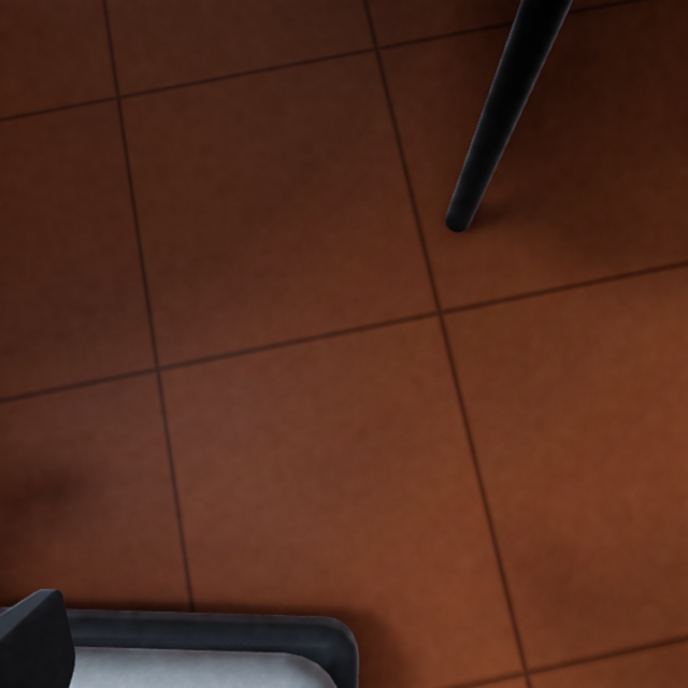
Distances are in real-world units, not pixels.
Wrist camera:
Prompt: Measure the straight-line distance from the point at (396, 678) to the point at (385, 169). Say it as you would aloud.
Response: forty-five centimetres

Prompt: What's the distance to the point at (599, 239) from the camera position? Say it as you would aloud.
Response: sixty-one centimetres

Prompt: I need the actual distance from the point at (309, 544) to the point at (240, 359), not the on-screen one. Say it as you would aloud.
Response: seventeen centimetres

